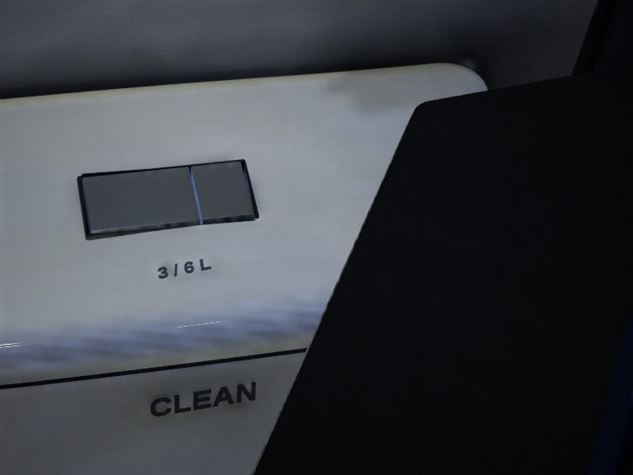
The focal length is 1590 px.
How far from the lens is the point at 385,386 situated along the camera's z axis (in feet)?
1.060

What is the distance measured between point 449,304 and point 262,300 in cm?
43.2

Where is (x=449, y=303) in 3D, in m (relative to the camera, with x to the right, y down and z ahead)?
(0.028, 0.014, 0.333)

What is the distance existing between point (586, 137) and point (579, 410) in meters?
0.081

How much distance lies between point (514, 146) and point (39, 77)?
54.4cm

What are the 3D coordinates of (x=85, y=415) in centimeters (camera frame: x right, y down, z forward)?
(-11.4, 8.8, 78.1)

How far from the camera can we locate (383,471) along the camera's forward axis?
0.305 metres

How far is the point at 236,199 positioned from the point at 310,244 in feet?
0.157

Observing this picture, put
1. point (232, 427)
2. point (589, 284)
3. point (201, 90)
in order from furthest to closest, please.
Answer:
point (201, 90)
point (232, 427)
point (589, 284)

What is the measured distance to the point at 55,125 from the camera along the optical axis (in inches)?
33.24

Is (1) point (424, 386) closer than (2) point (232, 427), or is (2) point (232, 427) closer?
(1) point (424, 386)

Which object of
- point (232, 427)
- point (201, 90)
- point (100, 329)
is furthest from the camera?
point (201, 90)

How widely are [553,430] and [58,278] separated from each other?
0.504 metres

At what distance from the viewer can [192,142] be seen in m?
0.840

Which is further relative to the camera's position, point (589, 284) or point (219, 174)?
point (219, 174)

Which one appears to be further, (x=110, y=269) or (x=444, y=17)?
(x=444, y=17)

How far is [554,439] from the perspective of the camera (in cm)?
29.1

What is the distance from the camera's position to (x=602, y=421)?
0.947ft

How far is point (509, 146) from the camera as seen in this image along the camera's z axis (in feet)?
1.193

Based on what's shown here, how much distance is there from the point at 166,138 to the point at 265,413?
155 millimetres

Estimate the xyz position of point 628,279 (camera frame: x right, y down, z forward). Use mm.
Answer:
(62, 8, 313)

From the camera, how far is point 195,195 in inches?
32.04

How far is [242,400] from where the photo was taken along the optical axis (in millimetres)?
797
